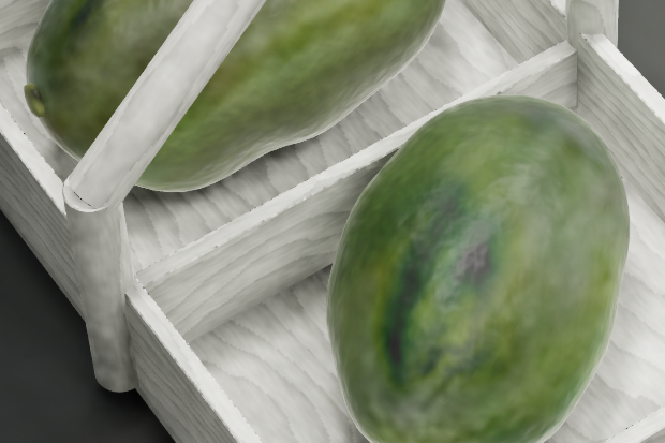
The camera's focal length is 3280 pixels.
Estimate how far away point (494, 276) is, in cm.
62.1
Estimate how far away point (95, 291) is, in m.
0.640
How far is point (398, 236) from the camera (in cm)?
62.8
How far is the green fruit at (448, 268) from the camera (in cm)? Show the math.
True span ≈ 5.8 cm
Edge pixels: (331, 268), (625, 268)
Span in pixels = 625 - 331 = 294 px
Distance = focal length * true span / span in pixels = 3280 * 5.8 / 294 = 64.7 cm
